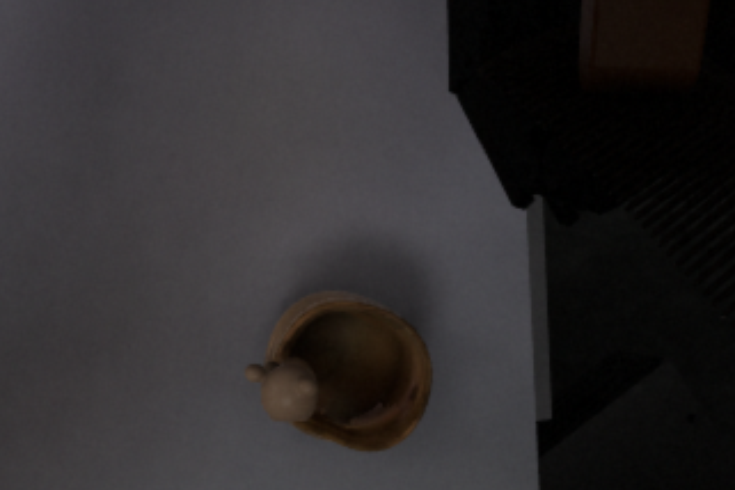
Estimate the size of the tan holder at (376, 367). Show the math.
True size ≈ 7.0 cm
Edge pixels: (315, 436), (374, 300)
Size in the image = sqrt((374 - 315)^2 + (436 - 300)^2) = 148 px
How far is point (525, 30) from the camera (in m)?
0.227
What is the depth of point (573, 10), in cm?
23.7
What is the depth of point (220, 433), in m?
0.381
